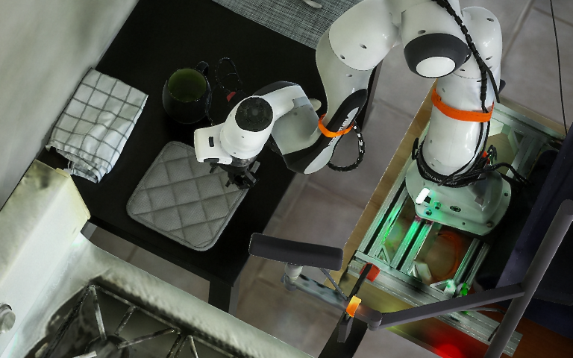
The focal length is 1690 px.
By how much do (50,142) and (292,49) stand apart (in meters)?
0.580

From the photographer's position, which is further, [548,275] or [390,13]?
[548,275]

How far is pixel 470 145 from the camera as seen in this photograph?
319.6 centimetres

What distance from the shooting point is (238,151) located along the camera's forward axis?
10.612ft

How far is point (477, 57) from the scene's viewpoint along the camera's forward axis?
3006 mm

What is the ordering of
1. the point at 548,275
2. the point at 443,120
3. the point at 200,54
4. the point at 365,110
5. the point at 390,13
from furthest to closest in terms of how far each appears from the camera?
the point at 365,110 > the point at 200,54 > the point at 548,275 > the point at 443,120 > the point at 390,13

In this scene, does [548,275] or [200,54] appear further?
[200,54]

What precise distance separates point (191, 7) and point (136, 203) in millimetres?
505

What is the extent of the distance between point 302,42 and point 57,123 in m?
0.576

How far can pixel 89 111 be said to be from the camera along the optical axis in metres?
3.624

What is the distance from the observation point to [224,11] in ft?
12.385

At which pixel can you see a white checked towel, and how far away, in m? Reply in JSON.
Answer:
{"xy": [87, 113], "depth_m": 3.621}

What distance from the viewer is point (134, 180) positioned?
11.729ft

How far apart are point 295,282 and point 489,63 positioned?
530 mm

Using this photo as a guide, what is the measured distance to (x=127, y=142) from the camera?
3.614 meters

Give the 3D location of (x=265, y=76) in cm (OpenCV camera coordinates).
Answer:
(-4.5, -22.6, 370.9)

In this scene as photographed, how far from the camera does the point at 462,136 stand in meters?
3.187

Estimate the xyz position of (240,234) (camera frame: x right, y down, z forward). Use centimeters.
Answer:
(-9.6, 11.7, 353.7)

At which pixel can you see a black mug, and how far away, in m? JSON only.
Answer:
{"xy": [177, 101], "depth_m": 3.543}
